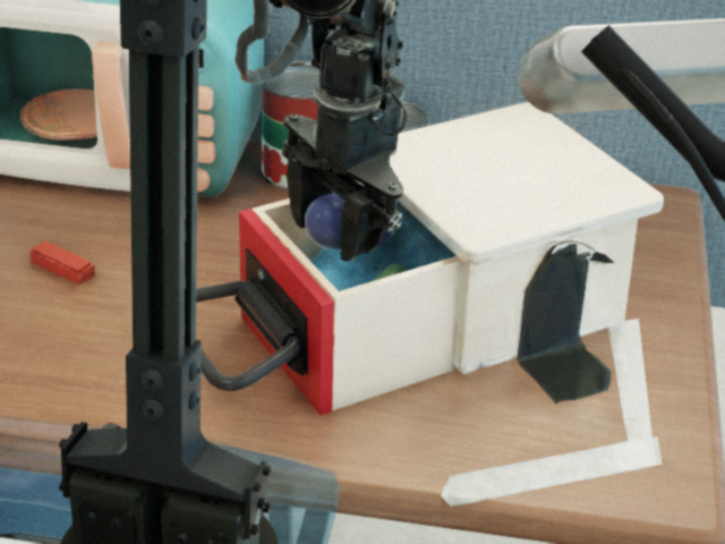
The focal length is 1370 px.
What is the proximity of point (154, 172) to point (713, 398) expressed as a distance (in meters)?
0.483

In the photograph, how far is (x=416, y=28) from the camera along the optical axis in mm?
1066

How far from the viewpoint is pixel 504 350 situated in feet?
2.928

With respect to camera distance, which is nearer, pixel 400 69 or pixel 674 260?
pixel 674 260

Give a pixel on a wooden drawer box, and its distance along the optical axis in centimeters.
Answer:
[577,238], 87.1 centimeters

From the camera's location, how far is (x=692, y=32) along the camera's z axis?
45.7 cm

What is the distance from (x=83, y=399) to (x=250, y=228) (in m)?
0.149

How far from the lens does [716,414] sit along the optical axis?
867 mm

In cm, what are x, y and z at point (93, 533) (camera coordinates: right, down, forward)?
(-11.7, 11.3, 59.5)

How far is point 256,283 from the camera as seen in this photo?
2.872 feet

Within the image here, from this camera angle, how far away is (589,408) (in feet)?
2.833

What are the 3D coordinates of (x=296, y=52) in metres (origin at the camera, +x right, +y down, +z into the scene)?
(-0.035, -0.116, 0.727)

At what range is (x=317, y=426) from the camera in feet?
2.755

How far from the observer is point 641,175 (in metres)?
1.105

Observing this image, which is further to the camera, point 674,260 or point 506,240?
point 674,260

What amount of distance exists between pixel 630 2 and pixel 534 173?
0.683 ft

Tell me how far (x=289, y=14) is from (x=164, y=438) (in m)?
0.579

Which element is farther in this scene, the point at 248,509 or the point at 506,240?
the point at 506,240

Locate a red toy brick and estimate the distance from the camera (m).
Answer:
(58, 264), 0.957 m
